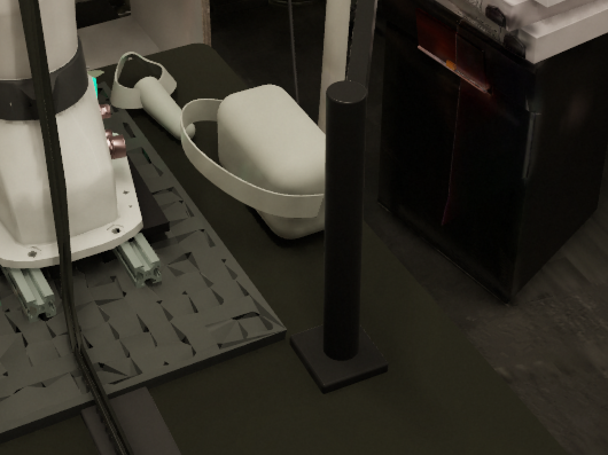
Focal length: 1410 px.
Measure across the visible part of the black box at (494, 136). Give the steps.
Actual size ~ 42.6 cm
Edges: (381, 129), (607, 143)
Apparent size = sqrt((607 - 381)**2 + (143 - 129)**2) = 226 px
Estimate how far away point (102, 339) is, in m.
1.251
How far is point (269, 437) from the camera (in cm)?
117.5
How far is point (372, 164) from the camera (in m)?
2.911
